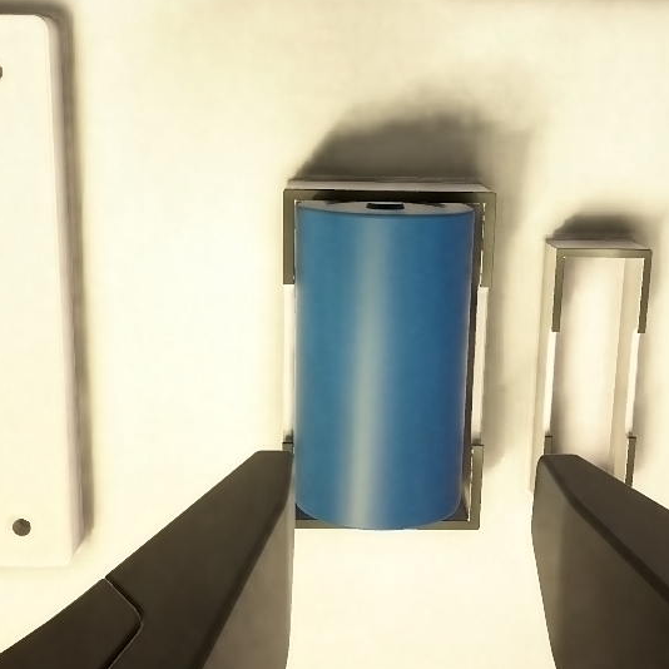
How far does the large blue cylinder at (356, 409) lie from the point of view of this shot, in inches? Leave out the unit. 7.0
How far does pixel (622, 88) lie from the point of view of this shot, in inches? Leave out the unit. 7.8
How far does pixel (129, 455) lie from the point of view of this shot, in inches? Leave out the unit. 8.4
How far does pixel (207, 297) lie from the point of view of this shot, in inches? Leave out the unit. 8.1
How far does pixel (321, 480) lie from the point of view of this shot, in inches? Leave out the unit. 7.3
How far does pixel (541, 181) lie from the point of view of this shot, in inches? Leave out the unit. 7.9
